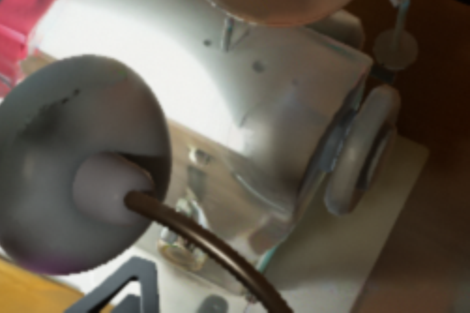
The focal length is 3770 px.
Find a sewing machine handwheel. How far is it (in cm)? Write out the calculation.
Location: (375, 120)
Edges: (327, 210), (389, 86)
Span in pixels = sqrt((389 - 327)**2 + (210 - 86)**2) = 139 px
Actual span ~ 7.8 cm
Distance from the camera = focal length * actual span / span in pixels = 3770 * 7.8 / 139 = 211.6 cm
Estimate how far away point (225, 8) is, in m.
2.069
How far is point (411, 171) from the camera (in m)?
2.285
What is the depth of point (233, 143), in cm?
210.0
